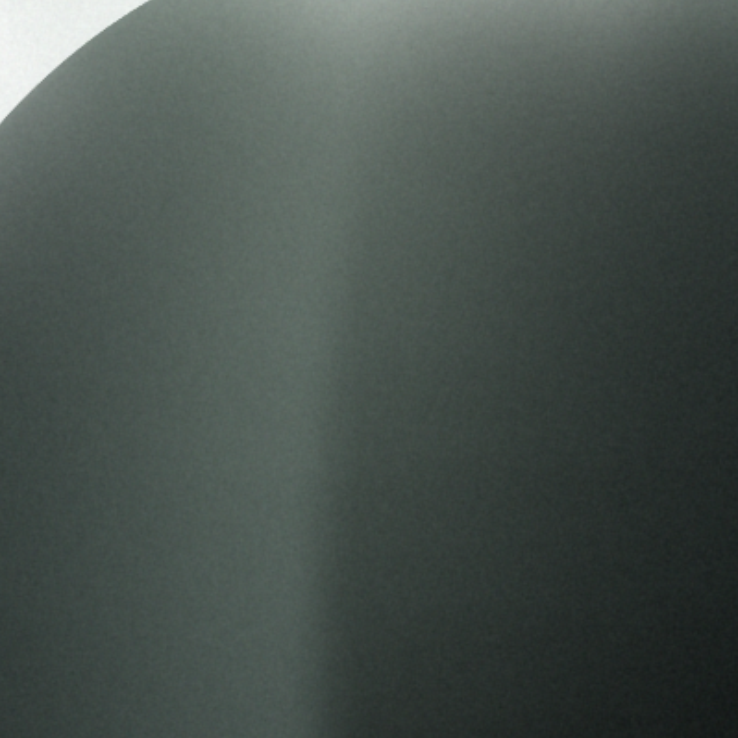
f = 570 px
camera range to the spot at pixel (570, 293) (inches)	1
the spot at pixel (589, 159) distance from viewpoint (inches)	1
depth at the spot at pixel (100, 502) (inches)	1
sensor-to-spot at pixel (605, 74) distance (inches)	1
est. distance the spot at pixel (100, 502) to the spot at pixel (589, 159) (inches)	1
